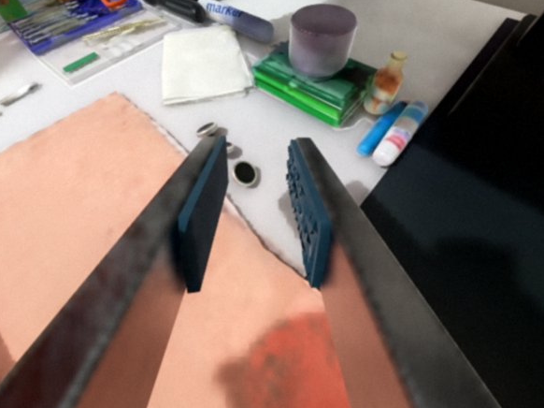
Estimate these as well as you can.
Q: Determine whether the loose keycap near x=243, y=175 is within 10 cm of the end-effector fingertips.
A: Yes
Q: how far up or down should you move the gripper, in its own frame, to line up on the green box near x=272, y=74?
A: Up by 2.6 cm
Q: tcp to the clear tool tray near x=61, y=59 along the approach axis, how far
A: ~16.8 cm
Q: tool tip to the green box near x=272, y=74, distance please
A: ~10.9 cm
